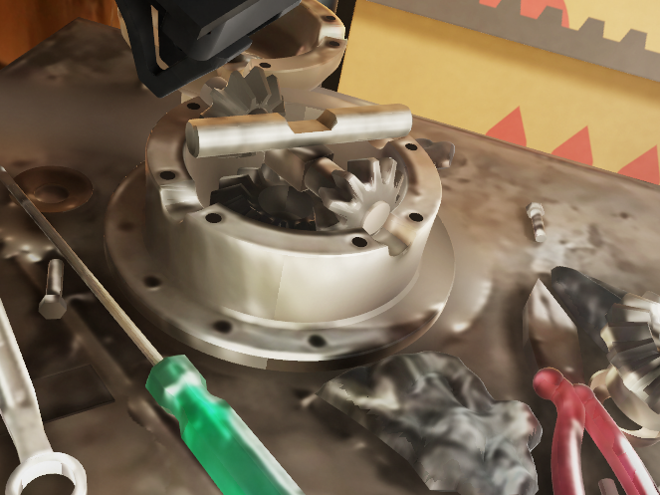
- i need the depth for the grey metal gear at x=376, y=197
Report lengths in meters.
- Depth: 0.372 m.
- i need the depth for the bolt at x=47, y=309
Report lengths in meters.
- Depth: 0.375 m.
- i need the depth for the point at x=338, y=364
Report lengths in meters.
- Depth: 0.371 m.
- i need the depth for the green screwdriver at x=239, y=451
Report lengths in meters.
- Depth: 0.308 m.
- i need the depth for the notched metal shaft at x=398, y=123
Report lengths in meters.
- Depth: 0.413 m.
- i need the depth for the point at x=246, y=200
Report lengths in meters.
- Depth: 0.417 m.
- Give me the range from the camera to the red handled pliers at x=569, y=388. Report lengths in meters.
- I'd say 0.387 m.
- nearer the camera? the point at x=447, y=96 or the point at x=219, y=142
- The closer one is the point at x=219, y=142.
